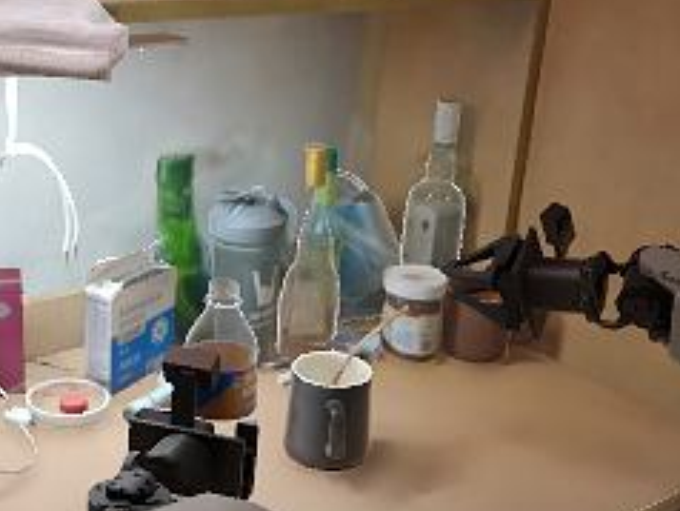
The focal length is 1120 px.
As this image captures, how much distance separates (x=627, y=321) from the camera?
43.38 inches

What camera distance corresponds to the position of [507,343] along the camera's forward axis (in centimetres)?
150.2

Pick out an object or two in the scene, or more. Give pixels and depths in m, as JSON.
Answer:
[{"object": "clear glass bottle", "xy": [298, 326], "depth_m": 1.431}]

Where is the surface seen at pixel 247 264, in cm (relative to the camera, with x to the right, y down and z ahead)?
(-11.3, 1.1, 135.5)

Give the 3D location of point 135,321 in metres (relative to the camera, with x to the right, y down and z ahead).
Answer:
(-0.243, 0.079, 1.322)

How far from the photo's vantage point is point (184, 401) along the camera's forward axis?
90.9 cm

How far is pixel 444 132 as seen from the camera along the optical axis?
4.944 ft

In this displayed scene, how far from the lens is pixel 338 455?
45.55 inches

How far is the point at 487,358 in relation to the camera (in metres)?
1.488

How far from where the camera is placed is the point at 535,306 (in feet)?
3.786

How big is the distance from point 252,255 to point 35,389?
11.83 inches

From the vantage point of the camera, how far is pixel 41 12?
95.4 cm

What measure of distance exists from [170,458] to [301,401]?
0.331 meters

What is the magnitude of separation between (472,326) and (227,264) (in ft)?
1.120
